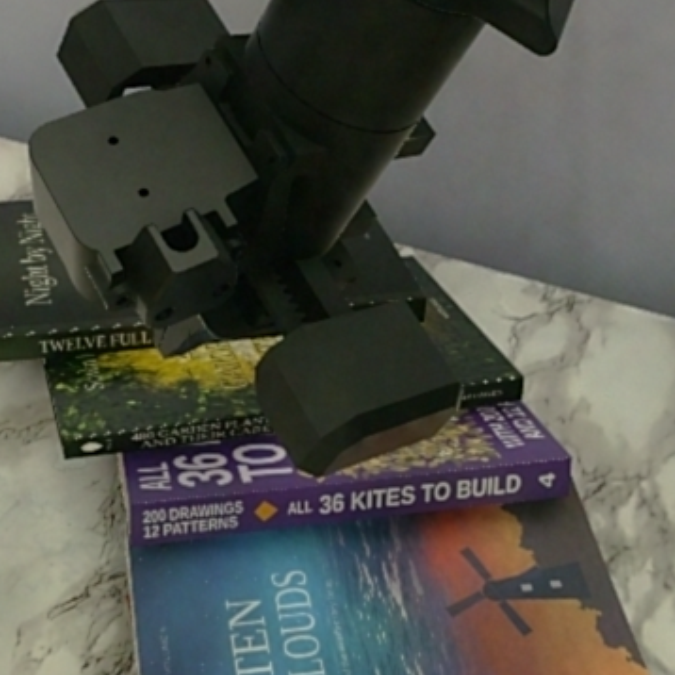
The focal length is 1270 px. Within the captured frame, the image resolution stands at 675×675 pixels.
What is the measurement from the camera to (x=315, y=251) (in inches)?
16.22

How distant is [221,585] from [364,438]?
0.183 meters

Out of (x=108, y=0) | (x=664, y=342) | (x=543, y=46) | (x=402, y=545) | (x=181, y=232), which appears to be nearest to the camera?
(x=543, y=46)

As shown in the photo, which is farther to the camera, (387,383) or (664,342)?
(664,342)

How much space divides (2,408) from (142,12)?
27.0 centimetres

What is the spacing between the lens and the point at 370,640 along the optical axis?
0.529 metres

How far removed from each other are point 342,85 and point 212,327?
100 mm

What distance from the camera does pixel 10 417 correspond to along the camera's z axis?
0.637m

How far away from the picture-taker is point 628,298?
0.801m

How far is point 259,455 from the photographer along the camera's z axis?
562 mm

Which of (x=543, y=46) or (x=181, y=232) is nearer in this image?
(x=543, y=46)

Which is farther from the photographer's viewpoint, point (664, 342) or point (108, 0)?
point (664, 342)

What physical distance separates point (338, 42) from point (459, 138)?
41.5 centimetres

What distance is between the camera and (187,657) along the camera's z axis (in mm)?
514

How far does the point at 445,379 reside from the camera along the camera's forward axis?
0.401 meters

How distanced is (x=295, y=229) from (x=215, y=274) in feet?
0.161

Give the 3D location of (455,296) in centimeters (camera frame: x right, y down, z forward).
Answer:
(6.8, -2.4, 73.4)

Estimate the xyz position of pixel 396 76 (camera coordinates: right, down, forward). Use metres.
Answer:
(0.016, -0.072, 0.348)

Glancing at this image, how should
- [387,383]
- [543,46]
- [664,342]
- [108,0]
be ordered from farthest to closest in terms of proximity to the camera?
[664,342] → [108,0] → [387,383] → [543,46]

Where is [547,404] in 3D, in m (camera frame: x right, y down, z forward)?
(0.114, 0.036, 0.686)

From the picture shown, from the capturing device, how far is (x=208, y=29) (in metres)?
0.450

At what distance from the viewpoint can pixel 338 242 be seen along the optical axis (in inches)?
17.12

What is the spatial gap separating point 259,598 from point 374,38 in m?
0.277
